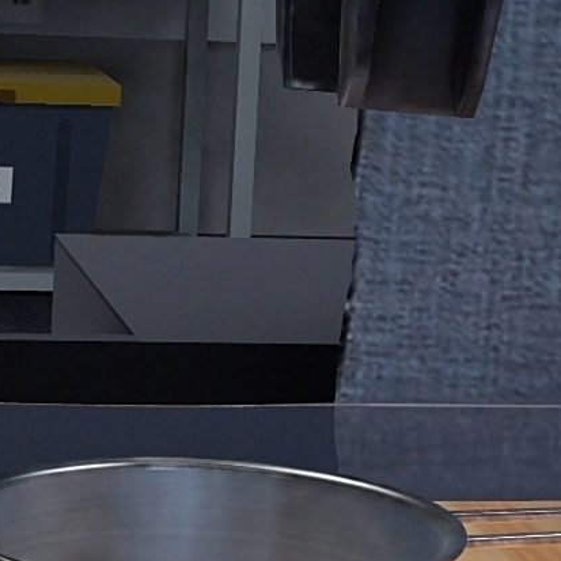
what is distance of pixel (533,334) to the camera
Use m. Return JSON. Answer: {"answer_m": 0.688}
How much farther than pixel (72,512) is pixel (558,109) from the camera? Use m. Return JSON. Answer: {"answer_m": 0.118}
What's the depth of pixel (296,16) in this frame? Use m. Return JSON. Answer: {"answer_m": 0.495}
So how far away from us is pixel (200,480) in this picture? Use m. Return JSON. Answer: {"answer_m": 0.569}
What's the distance to pixel (425,530) from the camera position? Use m. Return JSON. Answer: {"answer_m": 0.539}
